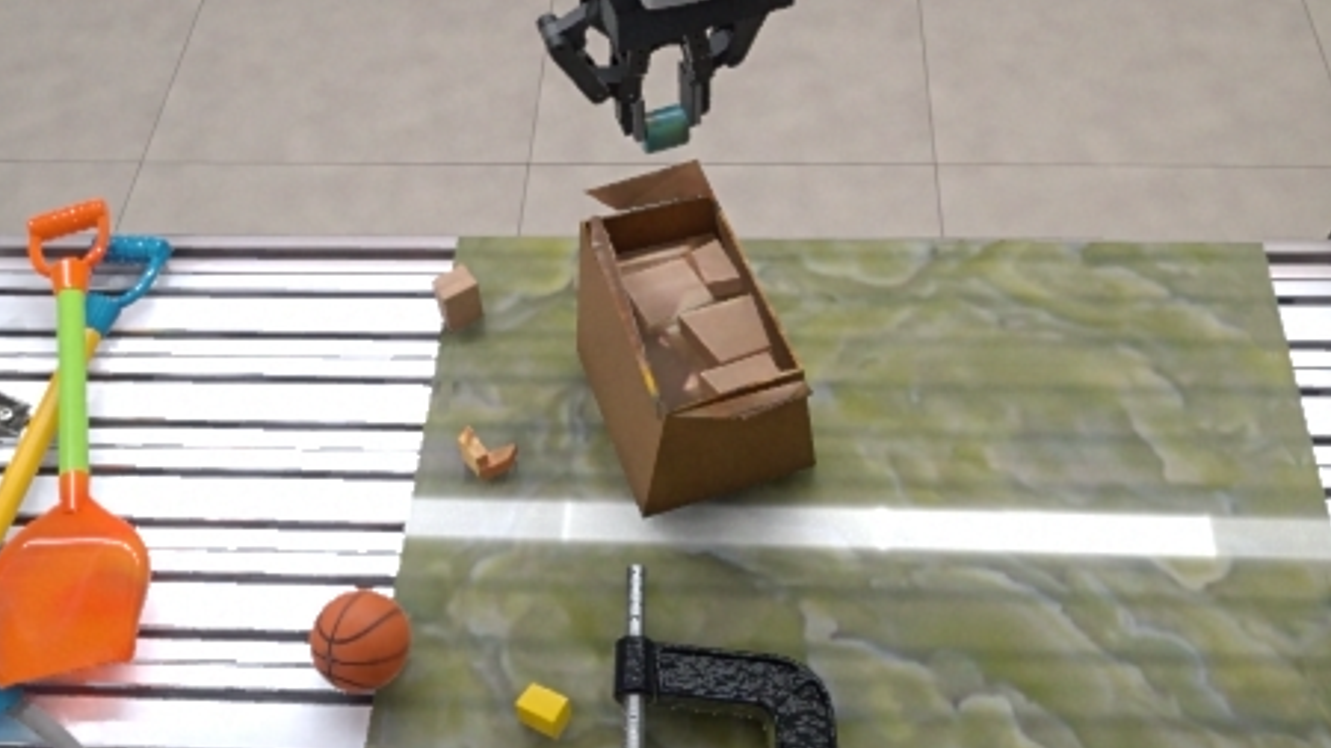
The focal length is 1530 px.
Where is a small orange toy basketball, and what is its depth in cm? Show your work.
Position in the image: (368, 640)
Edges: (360, 588), (360, 691)
Size in the image = 691 - 588 = 103 px
Actual size: about 6.0 cm
Distance from the camera = focal length * actual size / size in the image = 1530 * 6.0 / 103 = 89.1 cm
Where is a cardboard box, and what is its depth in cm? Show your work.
Position in the image: (661, 459)
Edges: (620, 180), (739, 487)
Size in the image = sqrt((739 - 620)^2 + (487 - 180)^2) = 329 px
Actual size: about 21.9 cm
Distance from the camera = focal length * actual size / size in the image = 1530 * 21.9 / 329 = 101.8 cm
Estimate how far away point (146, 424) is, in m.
1.110
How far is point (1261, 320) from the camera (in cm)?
109.9
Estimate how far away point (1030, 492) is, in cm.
101.7
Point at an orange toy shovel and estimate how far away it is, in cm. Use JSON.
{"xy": [90, 578], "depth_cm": 96.8}
